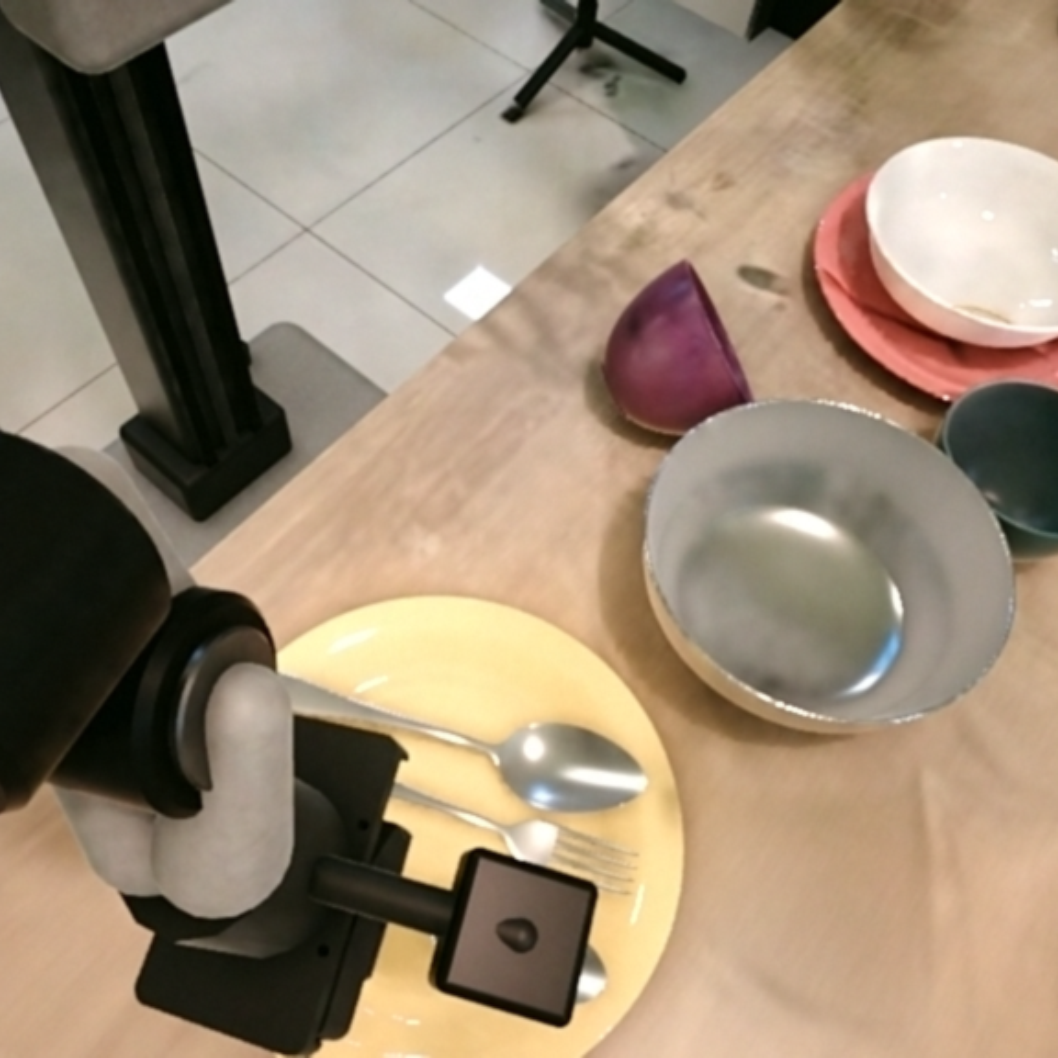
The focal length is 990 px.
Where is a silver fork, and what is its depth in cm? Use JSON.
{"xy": [522, 840], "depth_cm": 46.1}
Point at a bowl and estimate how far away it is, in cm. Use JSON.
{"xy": [787, 537], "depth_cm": 54.4}
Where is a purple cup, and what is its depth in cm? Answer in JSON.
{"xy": [682, 375], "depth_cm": 52.0}
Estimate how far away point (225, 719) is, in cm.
23.6
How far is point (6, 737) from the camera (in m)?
0.178
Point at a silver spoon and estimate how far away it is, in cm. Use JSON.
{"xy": [574, 759], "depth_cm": 47.9}
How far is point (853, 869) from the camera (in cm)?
46.8
